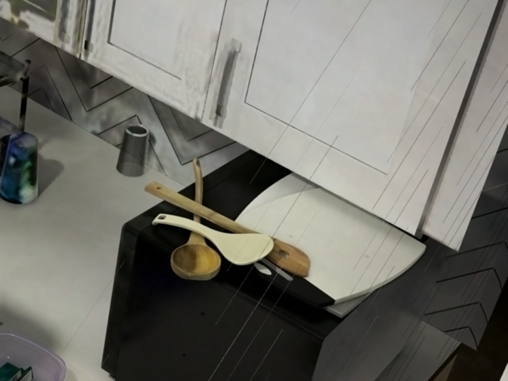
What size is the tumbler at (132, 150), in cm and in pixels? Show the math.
True span ≈ 12.3 cm
Edge pixels: (129, 176), (136, 123)
Apparent span = √((136 − 129)² + (176 − 123)²) = 53 px
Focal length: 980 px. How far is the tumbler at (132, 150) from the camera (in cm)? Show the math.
Distance from the camera = focal length × true span ÷ apparent span = 980 × 12.3 ÷ 53 = 227.4 cm
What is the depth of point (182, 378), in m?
1.57
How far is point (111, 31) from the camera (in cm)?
182.2
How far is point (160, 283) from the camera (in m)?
1.52
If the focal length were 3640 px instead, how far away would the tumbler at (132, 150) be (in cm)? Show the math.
Distance from the camera = focal length × true span ÷ apparent span = 3640 × 12.3 ÷ 53 = 844.8 cm
